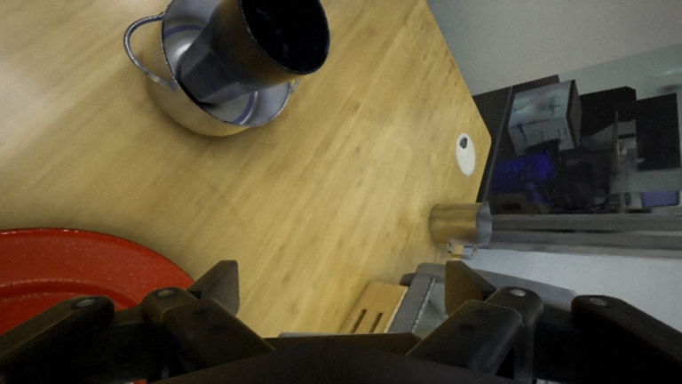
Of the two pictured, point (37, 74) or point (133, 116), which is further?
point (133, 116)

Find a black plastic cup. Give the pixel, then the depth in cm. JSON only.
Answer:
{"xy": [266, 43], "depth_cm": 29.2}

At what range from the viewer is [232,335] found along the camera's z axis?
0.06m

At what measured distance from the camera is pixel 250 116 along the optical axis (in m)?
0.35

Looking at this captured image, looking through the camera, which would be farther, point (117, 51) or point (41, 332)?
point (117, 51)

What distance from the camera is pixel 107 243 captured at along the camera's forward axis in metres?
0.23

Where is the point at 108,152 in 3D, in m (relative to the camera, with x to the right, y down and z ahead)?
(-0.181, -0.031, 0.261)

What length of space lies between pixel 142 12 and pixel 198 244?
0.21 metres

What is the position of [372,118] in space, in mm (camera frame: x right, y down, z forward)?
(47, -109, 499)

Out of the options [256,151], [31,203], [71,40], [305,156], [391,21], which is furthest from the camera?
[391,21]

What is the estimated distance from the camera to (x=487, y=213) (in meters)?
0.58

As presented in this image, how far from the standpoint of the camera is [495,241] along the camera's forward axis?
0.87m

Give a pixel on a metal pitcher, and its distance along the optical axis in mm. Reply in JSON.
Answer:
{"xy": [450, 226], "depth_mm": 561}

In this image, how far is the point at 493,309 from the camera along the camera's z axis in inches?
2.87

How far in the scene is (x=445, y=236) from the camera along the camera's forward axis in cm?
57.2

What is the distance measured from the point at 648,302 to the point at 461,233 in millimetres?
402

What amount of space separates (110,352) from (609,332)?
12.3cm

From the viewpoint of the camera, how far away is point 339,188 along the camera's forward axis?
1.442 ft

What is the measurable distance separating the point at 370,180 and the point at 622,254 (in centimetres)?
59.1
